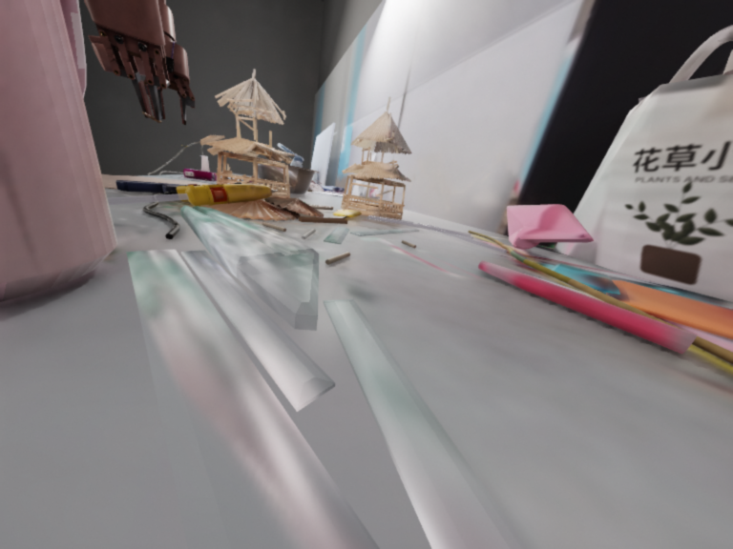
What is the depth value of the clear flat sheet at pixel x=270, y=275? Round it.
Answer:
12 centimetres or so.
Which of the blue cutter at pixel x=128, y=184 and the large wooden stick pagoda model at pixel x=259, y=105 is the camera farther from?
Answer:
The large wooden stick pagoda model is further away.
When you look at this picture and think about how far things are from the camera, which would you say is nearer, the clear flat strip at pixel x=207, y=372 or point x=707, y=258?
Answer:
Looks like the clear flat strip at pixel x=207, y=372.
Is point x=141, y=71 less than 200 centimetres from the camera?
Answer:
yep
